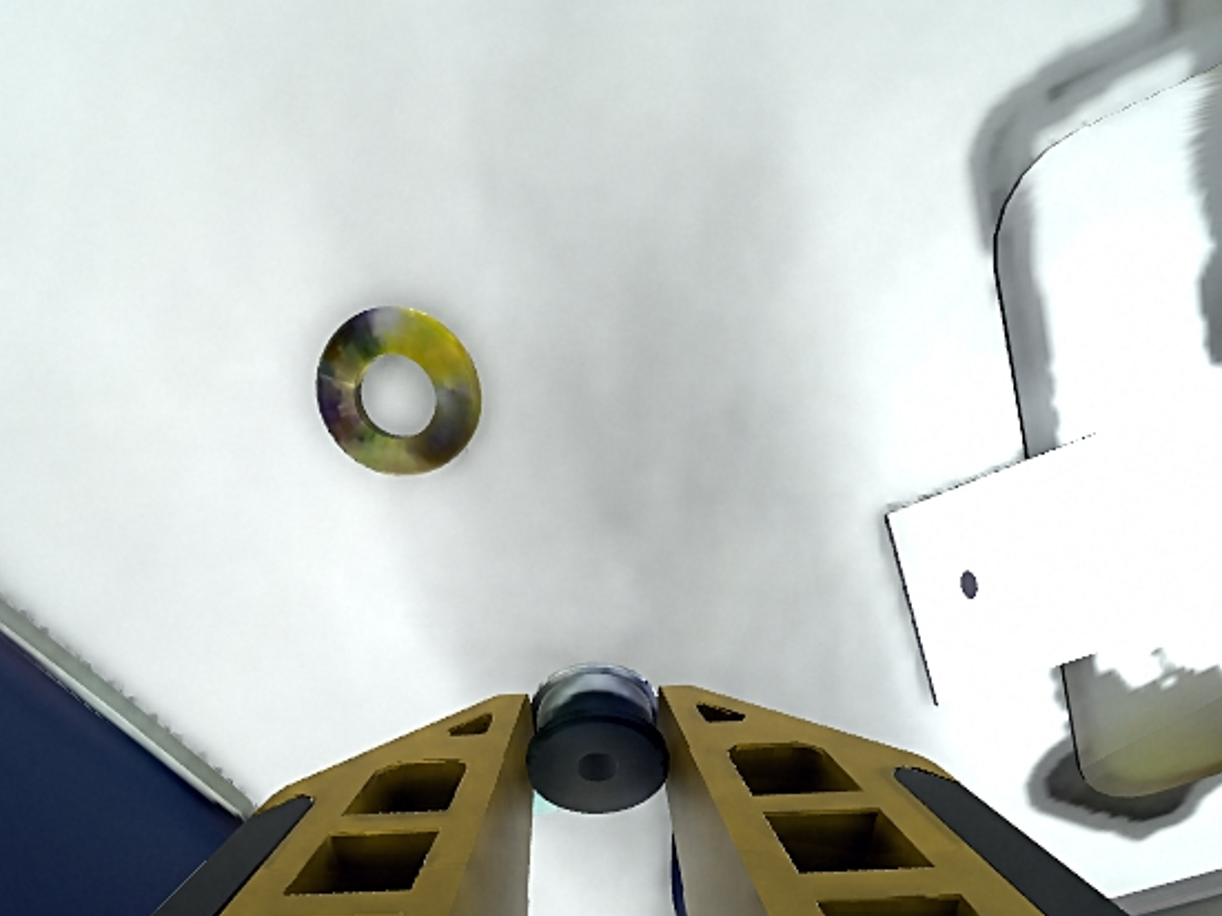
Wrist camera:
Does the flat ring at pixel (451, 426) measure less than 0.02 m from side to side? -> no
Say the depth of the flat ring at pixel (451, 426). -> 0.123 m
